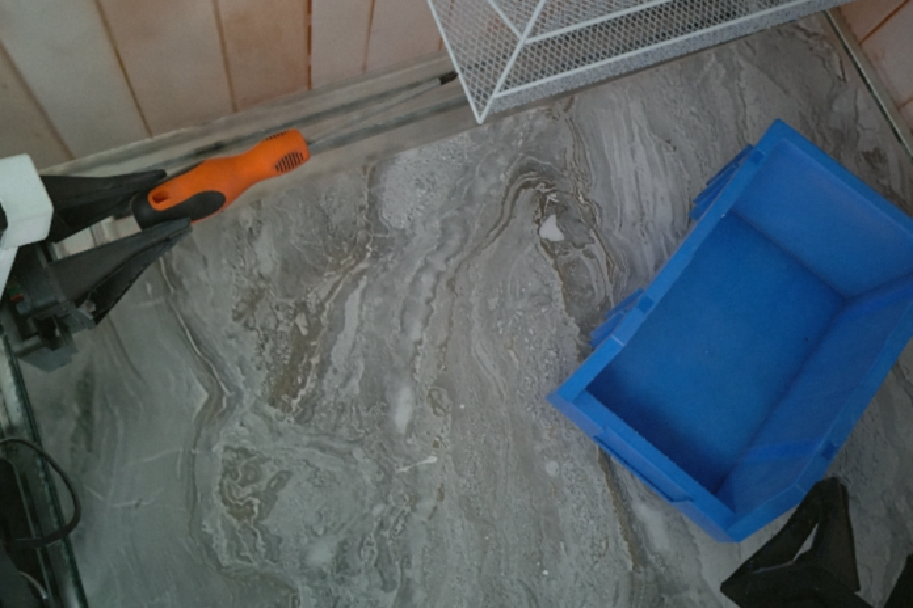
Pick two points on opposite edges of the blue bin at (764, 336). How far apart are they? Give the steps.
True size ~ 25.2 cm
Edges: (645, 484), (873, 188)
Apparent size = sqrt((873 - 645)**2 + (484 - 188)**2) = 374 px
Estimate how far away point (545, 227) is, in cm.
72.8
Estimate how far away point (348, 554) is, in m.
0.640
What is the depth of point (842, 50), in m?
0.805
